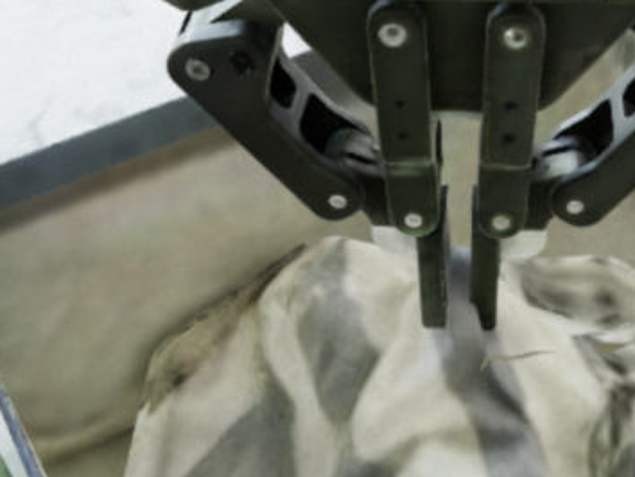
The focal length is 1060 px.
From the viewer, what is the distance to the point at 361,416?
30.0 centimetres

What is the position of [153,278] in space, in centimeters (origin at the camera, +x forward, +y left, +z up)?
(35.9, 5.3, -1.3)

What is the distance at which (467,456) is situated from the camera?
11.10 inches

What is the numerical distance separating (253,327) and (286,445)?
4.0 cm

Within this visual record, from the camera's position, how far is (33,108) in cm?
55.0

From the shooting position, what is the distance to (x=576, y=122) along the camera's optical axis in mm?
259

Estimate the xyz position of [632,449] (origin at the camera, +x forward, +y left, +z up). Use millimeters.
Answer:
(314, -95, -64)

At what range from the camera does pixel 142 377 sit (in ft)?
1.249

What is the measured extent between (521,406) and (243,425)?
106 millimetres

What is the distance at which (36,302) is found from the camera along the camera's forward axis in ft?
1.116

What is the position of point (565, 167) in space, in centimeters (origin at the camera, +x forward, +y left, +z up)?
(25.2, -6.0, 1.7)

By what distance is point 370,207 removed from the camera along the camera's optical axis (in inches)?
10.48

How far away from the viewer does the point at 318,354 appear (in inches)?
12.80

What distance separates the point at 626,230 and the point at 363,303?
16.9 cm

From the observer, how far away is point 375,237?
0.274 meters

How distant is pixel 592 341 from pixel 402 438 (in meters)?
0.072
